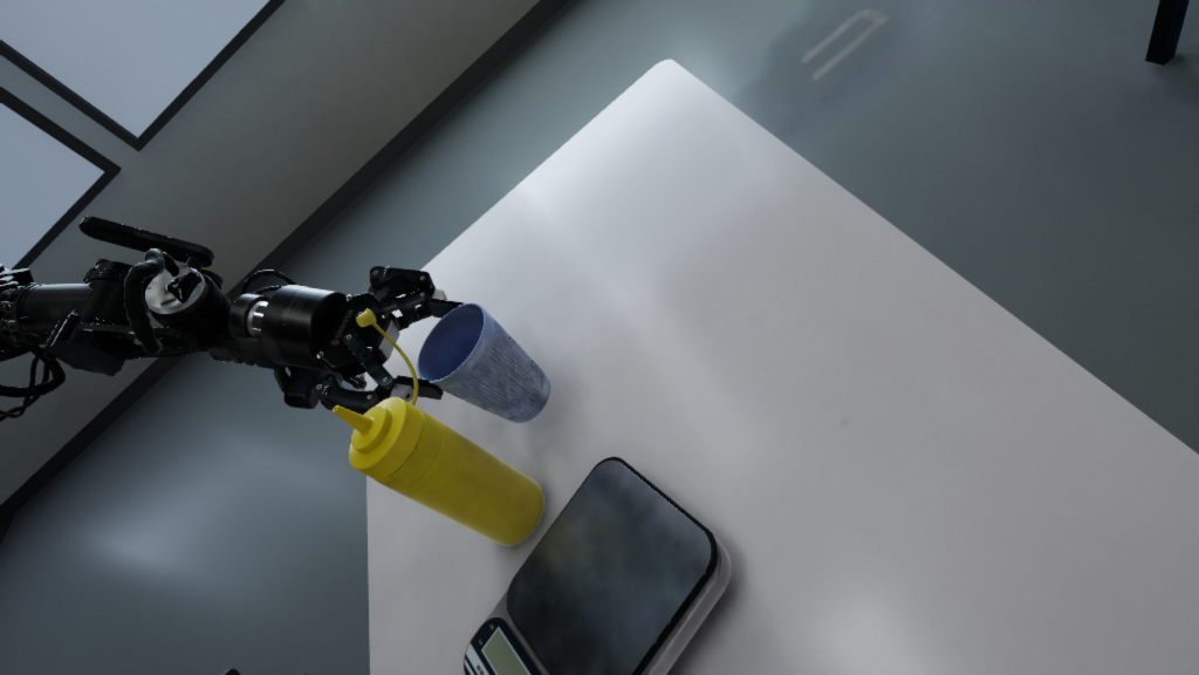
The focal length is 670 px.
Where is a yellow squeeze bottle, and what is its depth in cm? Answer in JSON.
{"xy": [504, 513], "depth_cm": 55.7}
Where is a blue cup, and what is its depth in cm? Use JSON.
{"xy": [486, 365], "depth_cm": 56.4}
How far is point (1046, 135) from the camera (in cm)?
137.9
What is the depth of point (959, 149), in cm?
149.0
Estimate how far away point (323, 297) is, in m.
0.59
